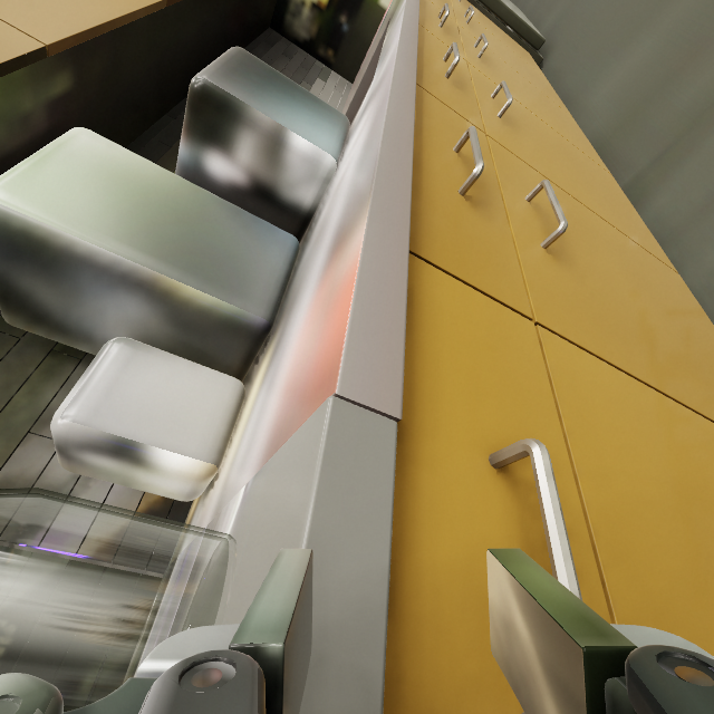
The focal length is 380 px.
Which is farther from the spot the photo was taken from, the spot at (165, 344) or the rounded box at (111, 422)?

spot at (165, 344)

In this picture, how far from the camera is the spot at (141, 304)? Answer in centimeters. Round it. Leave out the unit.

56

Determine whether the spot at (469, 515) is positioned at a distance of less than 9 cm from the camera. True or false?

false

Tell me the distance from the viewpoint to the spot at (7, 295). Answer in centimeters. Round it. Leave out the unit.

58

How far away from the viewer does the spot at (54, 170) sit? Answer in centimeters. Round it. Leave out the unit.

53

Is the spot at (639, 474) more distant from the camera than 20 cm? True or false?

true

